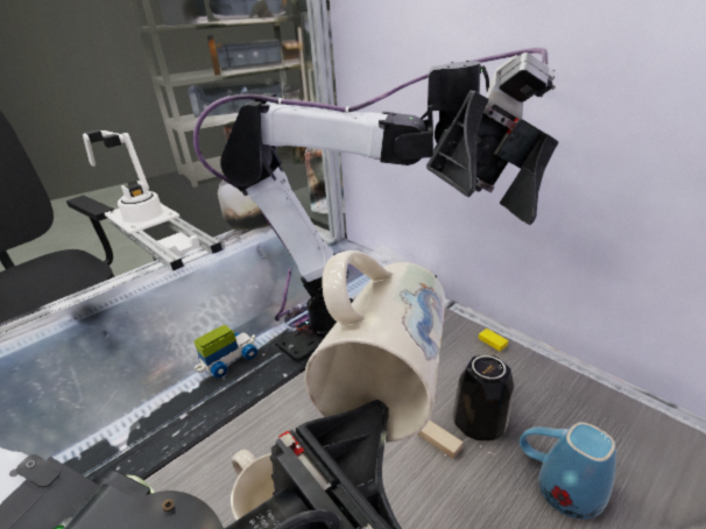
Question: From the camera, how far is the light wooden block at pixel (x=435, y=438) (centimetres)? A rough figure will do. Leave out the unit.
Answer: 63

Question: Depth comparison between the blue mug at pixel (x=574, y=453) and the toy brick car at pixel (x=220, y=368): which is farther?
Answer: toy brick car

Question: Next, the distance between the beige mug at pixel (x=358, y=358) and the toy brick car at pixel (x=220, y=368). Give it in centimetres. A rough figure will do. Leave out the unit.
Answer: 47

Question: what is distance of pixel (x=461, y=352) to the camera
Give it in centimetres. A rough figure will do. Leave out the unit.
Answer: 80

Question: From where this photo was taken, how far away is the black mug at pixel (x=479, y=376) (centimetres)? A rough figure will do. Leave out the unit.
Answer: 60

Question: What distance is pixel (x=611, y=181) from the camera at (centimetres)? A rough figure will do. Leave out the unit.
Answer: 67

